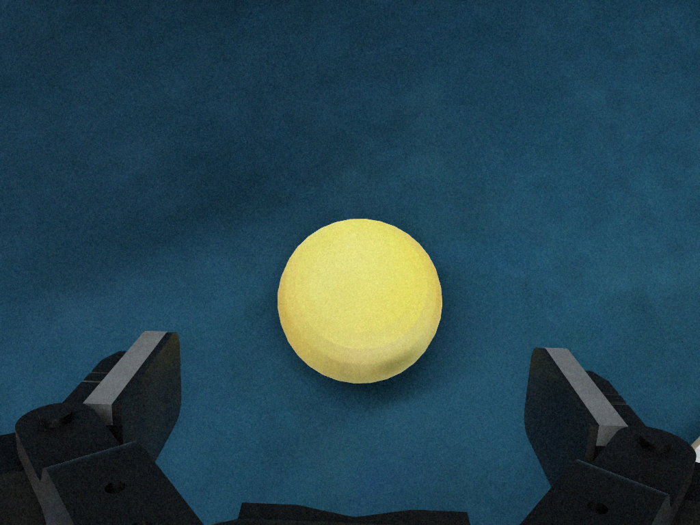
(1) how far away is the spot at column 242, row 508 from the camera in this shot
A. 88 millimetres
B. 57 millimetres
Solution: A. 88 millimetres
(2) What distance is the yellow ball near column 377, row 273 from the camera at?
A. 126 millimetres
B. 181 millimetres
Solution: B. 181 millimetres
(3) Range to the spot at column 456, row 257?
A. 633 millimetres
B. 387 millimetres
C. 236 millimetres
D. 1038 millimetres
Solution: C. 236 millimetres
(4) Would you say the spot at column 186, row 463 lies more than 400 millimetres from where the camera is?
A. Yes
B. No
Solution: B. No
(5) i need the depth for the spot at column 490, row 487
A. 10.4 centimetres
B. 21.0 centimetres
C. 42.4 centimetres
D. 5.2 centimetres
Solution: B. 21.0 centimetres
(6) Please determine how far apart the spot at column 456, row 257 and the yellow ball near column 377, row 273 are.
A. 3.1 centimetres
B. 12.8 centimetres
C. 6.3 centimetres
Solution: C. 6.3 centimetres
